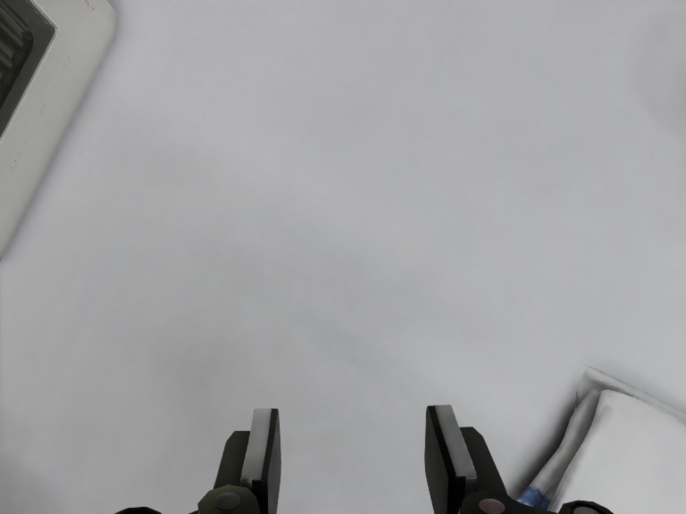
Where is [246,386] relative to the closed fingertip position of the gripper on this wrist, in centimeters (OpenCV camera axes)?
(-5.3, 1.9, 15.5)

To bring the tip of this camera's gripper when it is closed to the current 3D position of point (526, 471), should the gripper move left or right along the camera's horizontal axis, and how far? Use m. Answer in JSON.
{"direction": "right", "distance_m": 0.088}

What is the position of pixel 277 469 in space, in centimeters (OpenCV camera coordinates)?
(-1.7, 5.5, 16.9)

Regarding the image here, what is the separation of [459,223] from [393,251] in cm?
3.9

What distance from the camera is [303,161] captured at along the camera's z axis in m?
0.358

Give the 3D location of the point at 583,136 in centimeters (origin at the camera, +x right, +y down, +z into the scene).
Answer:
(13.1, -6.6, 35.6)

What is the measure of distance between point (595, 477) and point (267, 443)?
205 millimetres

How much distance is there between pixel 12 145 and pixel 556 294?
0.287 meters

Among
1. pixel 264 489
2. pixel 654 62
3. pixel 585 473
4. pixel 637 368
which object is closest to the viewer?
pixel 264 489

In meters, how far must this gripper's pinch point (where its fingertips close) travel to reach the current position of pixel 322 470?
0.158

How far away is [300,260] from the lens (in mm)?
348

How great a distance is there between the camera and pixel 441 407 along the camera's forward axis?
0.571 feet

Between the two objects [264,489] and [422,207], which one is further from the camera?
[422,207]

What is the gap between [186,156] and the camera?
36.0cm

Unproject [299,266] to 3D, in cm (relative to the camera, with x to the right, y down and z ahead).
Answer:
(-2.3, 0.5, 34.7)

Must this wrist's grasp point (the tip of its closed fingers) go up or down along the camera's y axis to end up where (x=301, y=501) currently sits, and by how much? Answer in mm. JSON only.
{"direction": "down", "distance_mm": 74}

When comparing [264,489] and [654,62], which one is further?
[654,62]

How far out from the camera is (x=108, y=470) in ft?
1.085

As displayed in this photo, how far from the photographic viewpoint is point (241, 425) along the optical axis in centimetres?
33.3

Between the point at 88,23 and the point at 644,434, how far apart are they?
349mm

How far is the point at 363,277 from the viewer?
34.5 centimetres

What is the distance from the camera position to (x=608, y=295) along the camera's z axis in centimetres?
34.0

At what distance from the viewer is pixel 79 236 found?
35.4 centimetres

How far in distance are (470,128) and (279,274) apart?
0.432 ft

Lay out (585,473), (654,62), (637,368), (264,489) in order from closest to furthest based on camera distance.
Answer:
(264,489), (585,473), (637,368), (654,62)

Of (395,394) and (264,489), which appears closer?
(264,489)

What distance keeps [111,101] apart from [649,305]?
0.312m
